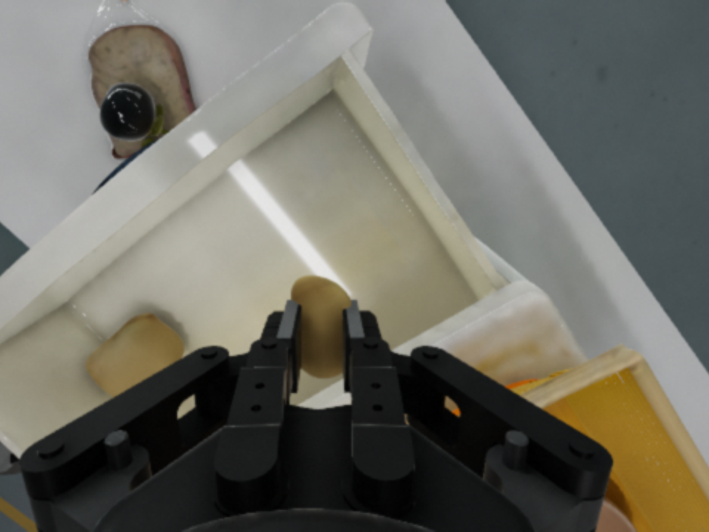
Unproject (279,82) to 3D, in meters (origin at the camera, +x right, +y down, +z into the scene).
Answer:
(-0.044, -0.108, 0.249)

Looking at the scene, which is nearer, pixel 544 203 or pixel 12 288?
pixel 12 288

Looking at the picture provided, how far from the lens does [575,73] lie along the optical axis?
4.072 feet

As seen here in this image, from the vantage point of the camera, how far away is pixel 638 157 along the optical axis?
52.04 inches

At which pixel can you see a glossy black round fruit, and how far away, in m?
(133, 117), 0.453 m

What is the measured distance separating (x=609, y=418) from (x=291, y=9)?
1.653ft

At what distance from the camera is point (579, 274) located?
0.612 meters

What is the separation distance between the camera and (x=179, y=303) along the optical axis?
16.46 inches

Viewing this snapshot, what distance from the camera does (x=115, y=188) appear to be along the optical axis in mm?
261

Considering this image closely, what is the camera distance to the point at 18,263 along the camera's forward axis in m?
0.272

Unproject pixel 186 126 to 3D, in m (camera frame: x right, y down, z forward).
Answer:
(-0.102, -0.084, 0.253)

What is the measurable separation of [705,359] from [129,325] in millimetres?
1834

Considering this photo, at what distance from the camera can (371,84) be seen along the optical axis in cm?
25.3

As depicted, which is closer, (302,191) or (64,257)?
(64,257)

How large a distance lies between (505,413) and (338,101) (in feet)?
1.044

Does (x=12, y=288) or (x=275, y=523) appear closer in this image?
(x=275, y=523)

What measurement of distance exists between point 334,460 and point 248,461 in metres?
0.021

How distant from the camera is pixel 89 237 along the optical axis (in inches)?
10.61
